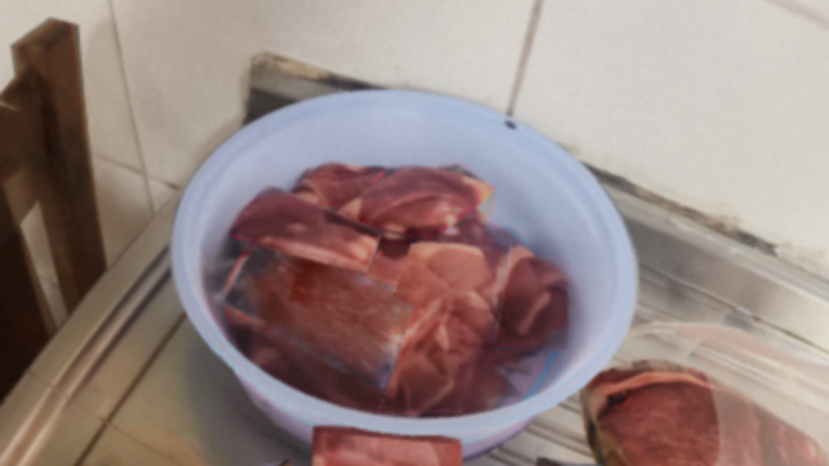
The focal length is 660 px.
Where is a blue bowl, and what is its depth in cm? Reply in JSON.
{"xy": [460, 131], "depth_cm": 42.3}
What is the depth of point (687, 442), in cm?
33.4
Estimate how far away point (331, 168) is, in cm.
41.7
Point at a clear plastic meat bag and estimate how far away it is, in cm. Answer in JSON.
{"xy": [811, 415], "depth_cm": 32.7}
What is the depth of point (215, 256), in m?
0.36
